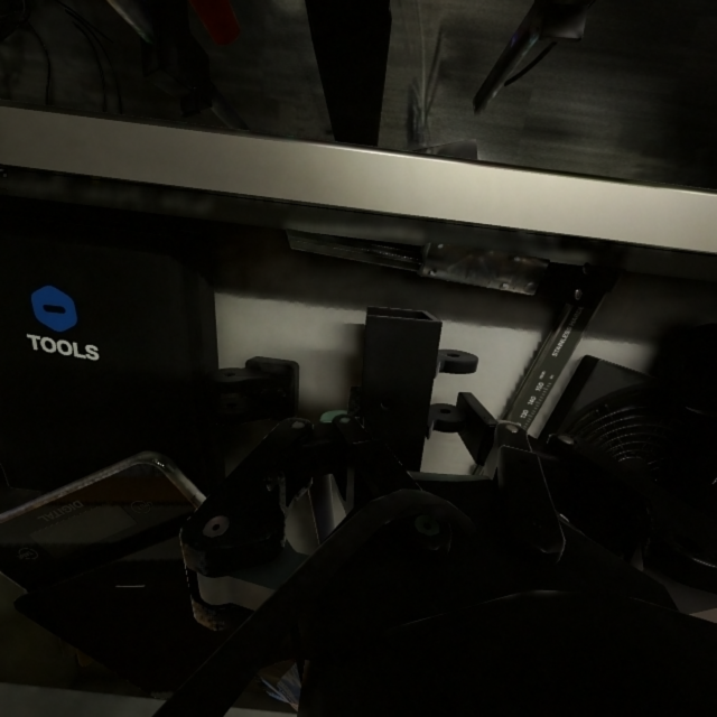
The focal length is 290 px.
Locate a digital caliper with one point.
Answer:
(559, 348)

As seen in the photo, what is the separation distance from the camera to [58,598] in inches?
7.28

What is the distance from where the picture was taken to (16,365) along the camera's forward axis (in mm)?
153

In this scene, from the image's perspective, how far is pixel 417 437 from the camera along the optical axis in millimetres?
135

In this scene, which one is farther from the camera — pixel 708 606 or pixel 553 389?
pixel 553 389

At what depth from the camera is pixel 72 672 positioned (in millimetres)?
273

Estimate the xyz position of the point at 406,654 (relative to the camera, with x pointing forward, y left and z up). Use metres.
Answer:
(0.036, -0.006, -0.036)

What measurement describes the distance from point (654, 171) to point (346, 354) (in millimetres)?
1195

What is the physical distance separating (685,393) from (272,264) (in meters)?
0.241

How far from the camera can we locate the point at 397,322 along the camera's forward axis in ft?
0.384

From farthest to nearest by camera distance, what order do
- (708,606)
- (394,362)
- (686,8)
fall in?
1. (686,8)
2. (394,362)
3. (708,606)

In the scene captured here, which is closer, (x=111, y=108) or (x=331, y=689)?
(x=331, y=689)

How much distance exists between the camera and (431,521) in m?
0.068

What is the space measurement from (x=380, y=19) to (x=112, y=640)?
1.841 feet

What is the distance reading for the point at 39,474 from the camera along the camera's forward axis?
0.184 metres

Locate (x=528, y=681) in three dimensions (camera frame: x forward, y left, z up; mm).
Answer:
(29, -17, -32)

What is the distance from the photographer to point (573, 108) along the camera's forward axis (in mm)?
795

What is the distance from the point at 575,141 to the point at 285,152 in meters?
1.105
